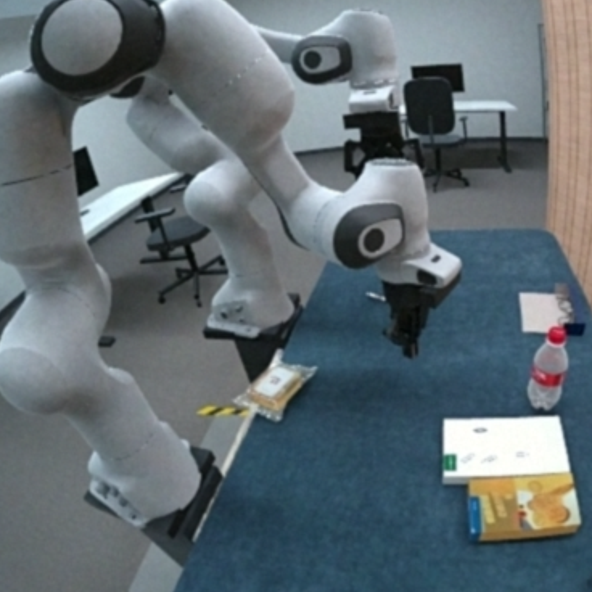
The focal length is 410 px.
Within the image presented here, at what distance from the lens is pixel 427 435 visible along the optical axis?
0.620 metres

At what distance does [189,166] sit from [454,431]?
72.6 centimetres

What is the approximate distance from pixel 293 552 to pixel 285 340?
51.9 cm

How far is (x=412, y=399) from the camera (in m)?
0.694

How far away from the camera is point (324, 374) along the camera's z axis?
806 millimetres

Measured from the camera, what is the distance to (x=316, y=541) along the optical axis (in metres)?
0.503

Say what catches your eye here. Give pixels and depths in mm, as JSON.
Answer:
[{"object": "clear bottle", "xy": [549, 393], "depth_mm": 562}, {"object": "plastic wrapped bread", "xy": [274, 394], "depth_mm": 738}]

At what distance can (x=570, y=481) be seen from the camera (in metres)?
0.441

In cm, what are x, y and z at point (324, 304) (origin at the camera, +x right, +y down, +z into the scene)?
(7.1, 2.2, 102.3)

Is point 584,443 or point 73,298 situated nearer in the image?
point 73,298

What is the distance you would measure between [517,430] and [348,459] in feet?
0.909

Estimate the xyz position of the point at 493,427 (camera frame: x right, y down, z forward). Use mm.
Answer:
(311, 208, 572)

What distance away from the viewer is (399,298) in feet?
2.006

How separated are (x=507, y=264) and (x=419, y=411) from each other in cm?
57.2

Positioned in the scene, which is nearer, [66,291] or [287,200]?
[66,291]

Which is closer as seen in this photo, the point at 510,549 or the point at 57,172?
the point at 57,172

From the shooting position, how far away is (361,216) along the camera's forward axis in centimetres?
49.2

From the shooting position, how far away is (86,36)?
24.3 cm
